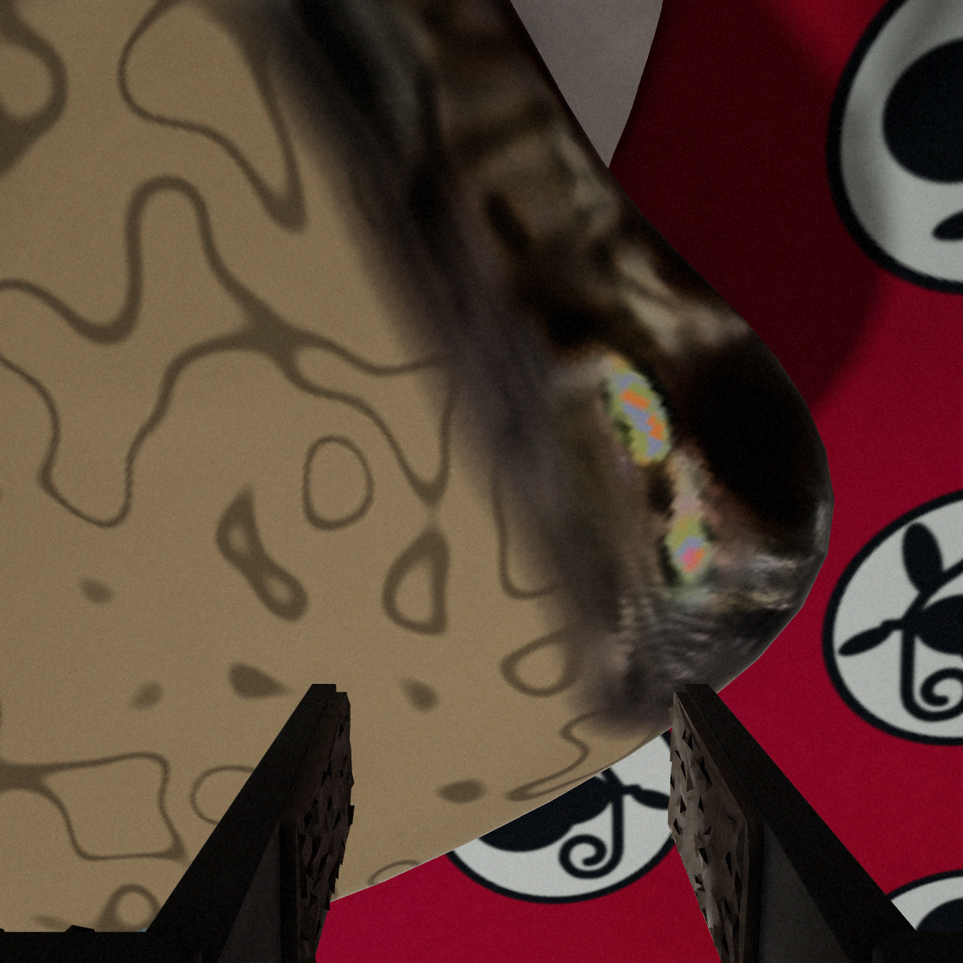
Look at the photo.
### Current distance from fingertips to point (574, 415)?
82 mm.

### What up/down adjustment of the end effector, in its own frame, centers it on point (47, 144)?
110 mm up.

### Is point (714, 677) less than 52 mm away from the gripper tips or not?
No.

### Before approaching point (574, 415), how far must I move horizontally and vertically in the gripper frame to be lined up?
16 mm to the right / 54 mm up.

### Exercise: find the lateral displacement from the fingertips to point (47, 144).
93 mm to the left.

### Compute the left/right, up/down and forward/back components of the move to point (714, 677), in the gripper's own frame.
59 mm to the right / 21 mm down / 99 mm forward.

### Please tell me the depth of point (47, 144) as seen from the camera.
195 mm.

